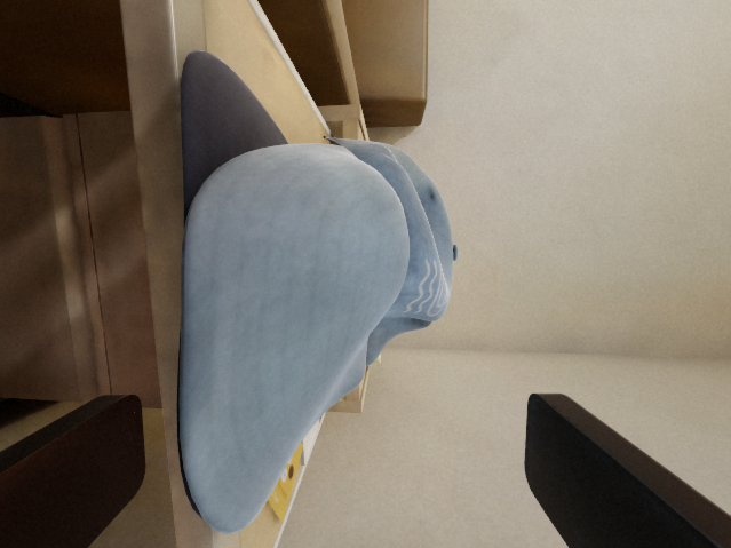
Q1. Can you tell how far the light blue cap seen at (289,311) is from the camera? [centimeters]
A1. 7.7 centimeters

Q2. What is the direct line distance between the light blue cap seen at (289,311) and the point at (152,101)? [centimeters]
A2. 9.1 centimeters

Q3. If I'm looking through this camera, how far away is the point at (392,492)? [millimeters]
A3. 361 millimeters

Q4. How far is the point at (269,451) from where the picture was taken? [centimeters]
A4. 9.6 centimeters

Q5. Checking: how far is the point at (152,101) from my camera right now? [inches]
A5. 3.8 inches

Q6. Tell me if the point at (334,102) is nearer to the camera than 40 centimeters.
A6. no

